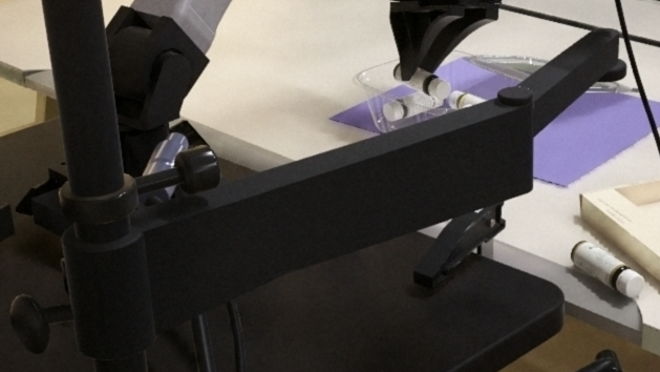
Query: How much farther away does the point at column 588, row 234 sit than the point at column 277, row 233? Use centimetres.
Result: 45.3cm
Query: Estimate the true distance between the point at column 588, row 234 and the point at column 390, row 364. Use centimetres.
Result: 34.1cm
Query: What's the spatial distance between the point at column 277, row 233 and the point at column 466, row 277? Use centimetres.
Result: 34.0cm
